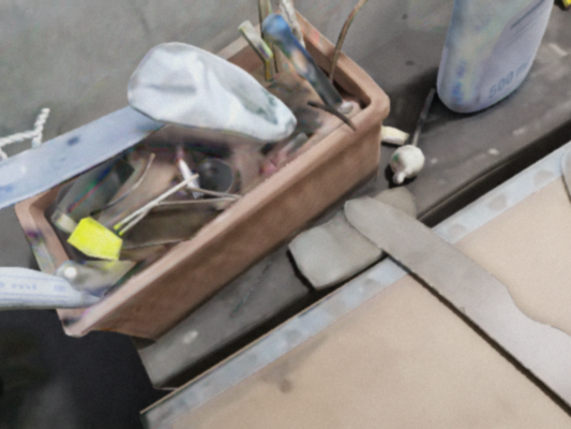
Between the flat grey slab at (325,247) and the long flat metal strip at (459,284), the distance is 0.108m.
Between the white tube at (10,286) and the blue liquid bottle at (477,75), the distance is 0.359m.
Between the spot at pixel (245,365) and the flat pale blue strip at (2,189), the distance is 0.221m.
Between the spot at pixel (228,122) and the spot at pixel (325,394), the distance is 0.216m.
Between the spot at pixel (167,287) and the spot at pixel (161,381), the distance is 0.106m.
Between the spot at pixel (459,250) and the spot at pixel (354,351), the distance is 0.112m.
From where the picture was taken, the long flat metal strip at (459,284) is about 0.389m away.
